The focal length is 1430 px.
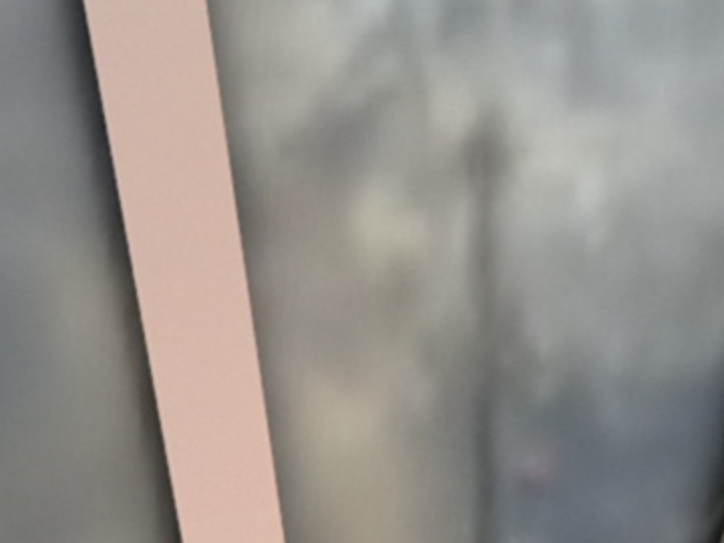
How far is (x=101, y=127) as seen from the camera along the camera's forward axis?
162mm

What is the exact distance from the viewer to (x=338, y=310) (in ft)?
0.59

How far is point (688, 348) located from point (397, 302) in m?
0.04

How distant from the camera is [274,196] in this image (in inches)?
6.70

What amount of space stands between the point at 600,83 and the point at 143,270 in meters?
0.06

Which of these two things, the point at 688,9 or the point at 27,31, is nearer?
the point at 27,31

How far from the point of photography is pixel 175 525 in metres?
0.18

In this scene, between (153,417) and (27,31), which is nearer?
(27,31)

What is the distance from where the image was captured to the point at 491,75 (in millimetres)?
172

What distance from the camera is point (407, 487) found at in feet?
0.63

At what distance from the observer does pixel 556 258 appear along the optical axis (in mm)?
184

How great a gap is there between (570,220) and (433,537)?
0.159 ft

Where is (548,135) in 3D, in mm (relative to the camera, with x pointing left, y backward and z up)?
(-23, -177, 17)

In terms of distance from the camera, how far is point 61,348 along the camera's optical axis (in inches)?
6.74

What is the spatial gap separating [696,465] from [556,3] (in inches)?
2.89

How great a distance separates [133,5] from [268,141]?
2.5cm

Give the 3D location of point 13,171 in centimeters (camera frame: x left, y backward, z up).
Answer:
(3.9, -16.1, 1.1)

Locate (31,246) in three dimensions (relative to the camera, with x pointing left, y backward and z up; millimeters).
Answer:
(38, -165, 3)

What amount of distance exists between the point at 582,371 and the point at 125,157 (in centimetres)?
7.1

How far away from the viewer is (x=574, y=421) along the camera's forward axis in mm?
196
